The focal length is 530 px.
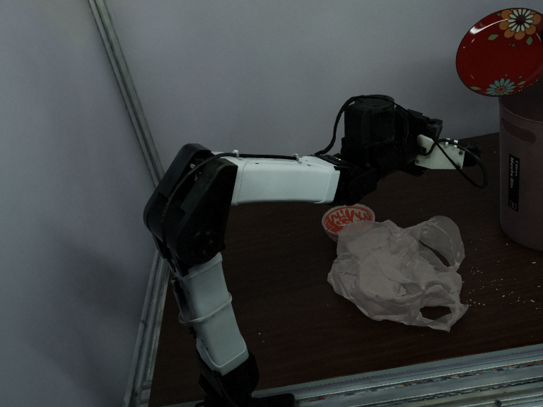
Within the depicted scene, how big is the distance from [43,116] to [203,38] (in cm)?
52.9

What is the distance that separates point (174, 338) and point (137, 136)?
0.605 meters

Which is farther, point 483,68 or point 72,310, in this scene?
point 483,68

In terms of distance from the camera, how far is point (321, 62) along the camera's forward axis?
1328mm

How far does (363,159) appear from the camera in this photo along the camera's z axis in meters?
0.757

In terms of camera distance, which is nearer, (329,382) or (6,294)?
(6,294)

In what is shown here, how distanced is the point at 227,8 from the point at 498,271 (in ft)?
2.732

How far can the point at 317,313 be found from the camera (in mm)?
1005

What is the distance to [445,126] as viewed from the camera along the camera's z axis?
1444 millimetres

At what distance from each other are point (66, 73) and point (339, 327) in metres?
0.697

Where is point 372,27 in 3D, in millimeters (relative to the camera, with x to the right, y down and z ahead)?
(245, -429, 1287)

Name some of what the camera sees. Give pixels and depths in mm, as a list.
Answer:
- red plate (484, 60): 918 mm
- plastic bag (401, 263): 980 mm

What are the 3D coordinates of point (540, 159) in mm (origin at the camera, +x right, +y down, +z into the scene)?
(465, -76, 914)

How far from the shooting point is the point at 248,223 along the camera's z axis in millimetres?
1293

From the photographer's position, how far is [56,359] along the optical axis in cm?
76.7

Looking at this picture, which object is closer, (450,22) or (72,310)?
(72,310)

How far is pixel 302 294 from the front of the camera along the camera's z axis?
3.459 ft

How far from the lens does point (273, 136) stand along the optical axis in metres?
1.432
